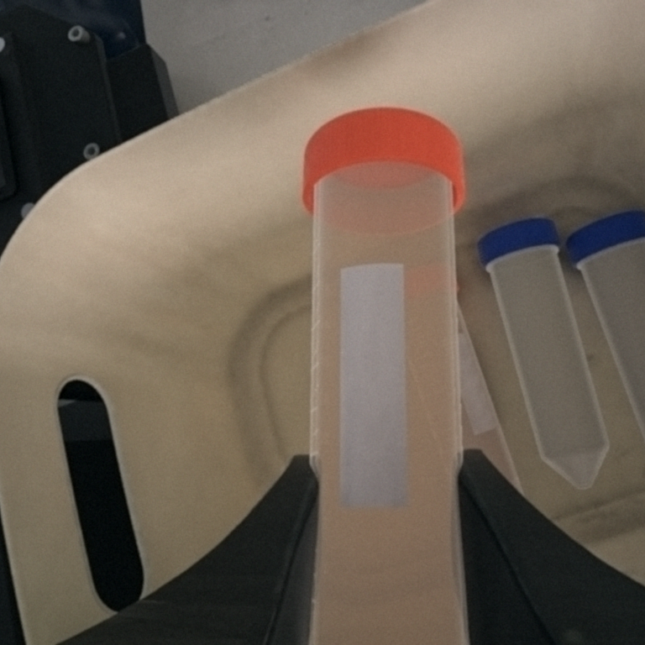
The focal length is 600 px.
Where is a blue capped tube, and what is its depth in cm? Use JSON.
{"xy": [559, 432], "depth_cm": 24.4}
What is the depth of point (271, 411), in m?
0.304
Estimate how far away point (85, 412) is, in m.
0.899
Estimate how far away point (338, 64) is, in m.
0.170
